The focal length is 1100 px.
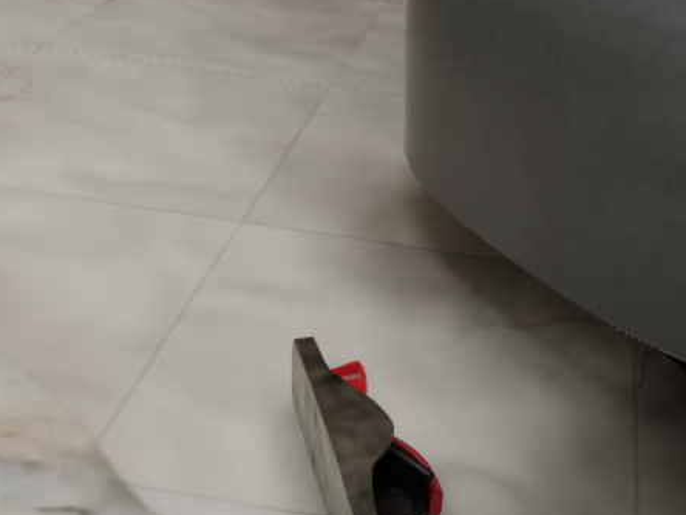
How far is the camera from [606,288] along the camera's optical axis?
26.38 inches

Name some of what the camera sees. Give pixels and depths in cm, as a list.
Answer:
- grey hand plane [351,447]: 59.4 cm

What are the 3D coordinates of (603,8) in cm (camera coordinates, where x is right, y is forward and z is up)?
(15.3, 64.3, 14.7)

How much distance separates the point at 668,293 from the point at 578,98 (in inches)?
4.97

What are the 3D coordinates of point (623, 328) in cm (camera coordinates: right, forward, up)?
(17.3, 67.0, -4.4)

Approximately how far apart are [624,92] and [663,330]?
0.14m

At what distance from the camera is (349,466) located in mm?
582

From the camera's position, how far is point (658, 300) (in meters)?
0.64

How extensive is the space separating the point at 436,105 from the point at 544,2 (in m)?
0.13

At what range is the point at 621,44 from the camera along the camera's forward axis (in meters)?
0.62

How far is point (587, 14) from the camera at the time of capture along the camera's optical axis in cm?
64.7

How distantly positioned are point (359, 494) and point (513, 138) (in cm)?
26.0

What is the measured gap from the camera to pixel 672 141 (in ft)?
1.96

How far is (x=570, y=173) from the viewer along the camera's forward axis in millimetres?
663

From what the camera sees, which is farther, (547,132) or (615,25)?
(547,132)

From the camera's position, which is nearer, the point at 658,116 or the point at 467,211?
the point at 658,116

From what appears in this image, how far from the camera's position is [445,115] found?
2.521 ft

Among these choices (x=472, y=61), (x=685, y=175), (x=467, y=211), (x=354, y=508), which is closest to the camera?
(x=354, y=508)
